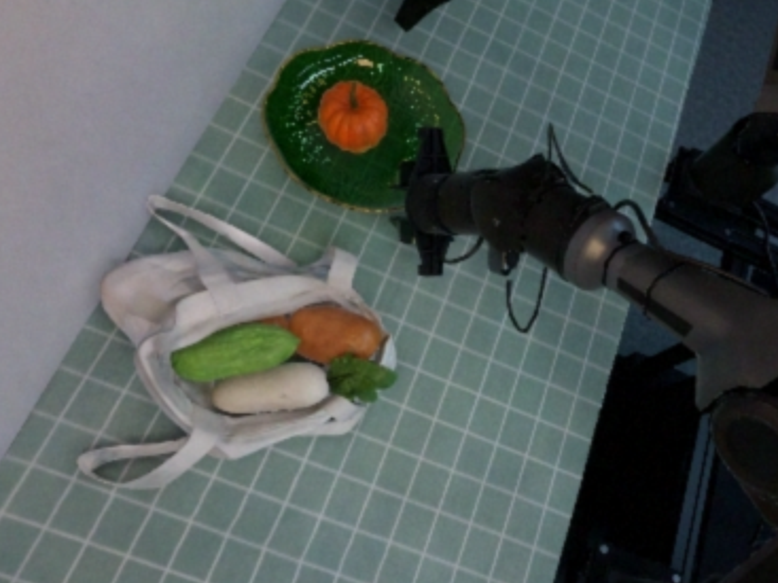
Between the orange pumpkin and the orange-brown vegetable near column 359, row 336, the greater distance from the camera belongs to the orange pumpkin.
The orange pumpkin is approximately 0.08 m in width.
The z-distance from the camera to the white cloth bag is 0.53 m.
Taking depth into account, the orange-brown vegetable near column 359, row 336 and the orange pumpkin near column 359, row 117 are 0.29 m apart.
